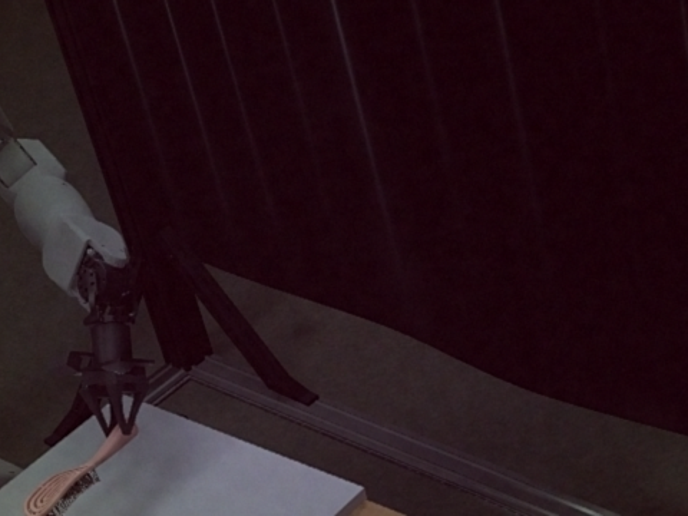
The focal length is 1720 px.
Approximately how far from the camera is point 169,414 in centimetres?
258.0

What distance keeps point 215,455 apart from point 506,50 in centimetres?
97.0

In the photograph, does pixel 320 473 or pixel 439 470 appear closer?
pixel 320 473

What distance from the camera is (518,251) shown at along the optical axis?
3299mm

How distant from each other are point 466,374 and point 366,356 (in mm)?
250

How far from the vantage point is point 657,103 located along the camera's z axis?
2889 millimetres

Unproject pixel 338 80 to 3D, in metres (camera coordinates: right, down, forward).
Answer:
(-0.010, -0.357, 3.481)

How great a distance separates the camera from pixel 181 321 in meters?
3.74

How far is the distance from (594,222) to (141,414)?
38.19 inches

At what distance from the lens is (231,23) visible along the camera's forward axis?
359.0 centimetres

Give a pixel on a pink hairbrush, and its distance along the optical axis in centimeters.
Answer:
(45, 503), 227.4 centimeters

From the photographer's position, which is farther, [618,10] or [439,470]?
[439,470]

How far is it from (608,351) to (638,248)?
26.5cm

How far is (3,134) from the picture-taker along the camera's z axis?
2.75m

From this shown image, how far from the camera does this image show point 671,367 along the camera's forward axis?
3192mm

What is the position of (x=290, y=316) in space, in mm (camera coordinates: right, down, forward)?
(-122, 132, 3924)

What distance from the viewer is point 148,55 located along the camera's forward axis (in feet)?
12.82

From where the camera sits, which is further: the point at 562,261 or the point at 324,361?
the point at 324,361
